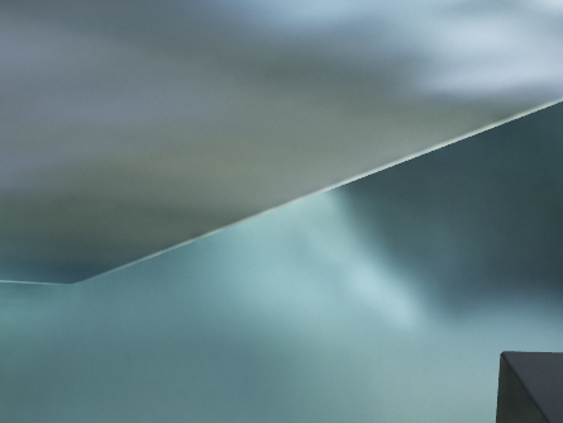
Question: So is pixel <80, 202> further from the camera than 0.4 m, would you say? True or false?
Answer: False

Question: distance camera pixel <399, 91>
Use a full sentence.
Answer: From where the picture was taken, pixel <399, 91> is about 0.134 m away.

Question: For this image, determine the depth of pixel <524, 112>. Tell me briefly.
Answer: The depth at pixel <524, 112> is 0.149 m.

